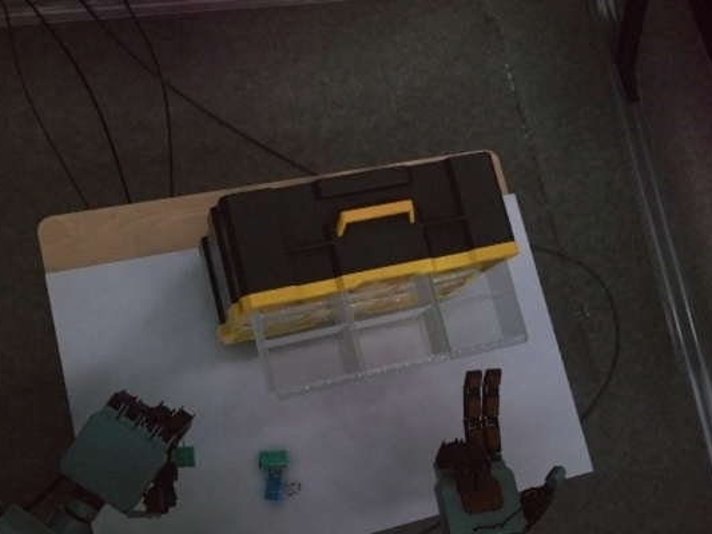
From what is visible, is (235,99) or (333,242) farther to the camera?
(235,99)

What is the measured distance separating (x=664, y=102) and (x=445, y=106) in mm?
631

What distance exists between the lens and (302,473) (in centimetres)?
148.0

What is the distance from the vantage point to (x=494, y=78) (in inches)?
96.83

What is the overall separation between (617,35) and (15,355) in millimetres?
1723

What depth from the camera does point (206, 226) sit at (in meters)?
1.555

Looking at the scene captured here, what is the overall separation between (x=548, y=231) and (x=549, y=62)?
1.537 ft

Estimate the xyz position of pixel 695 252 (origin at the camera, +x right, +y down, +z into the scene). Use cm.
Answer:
(88.9, -3.7, 248.0)

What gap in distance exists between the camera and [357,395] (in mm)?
1528

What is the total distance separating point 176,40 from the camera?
2279 millimetres

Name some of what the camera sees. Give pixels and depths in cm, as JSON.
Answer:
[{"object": "blue binder clip", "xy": [275, 483], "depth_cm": 145.0}]

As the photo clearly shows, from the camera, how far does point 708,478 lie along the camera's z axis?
92.12 inches

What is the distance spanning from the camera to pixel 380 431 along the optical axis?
152.3 cm

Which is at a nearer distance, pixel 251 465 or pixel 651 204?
pixel 251 465

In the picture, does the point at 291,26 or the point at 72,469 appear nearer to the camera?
the point at 72,469

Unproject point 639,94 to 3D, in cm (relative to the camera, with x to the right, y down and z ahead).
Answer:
(75.6, -46.2, 252.9)

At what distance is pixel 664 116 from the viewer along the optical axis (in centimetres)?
255.5

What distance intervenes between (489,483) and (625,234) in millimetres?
1371
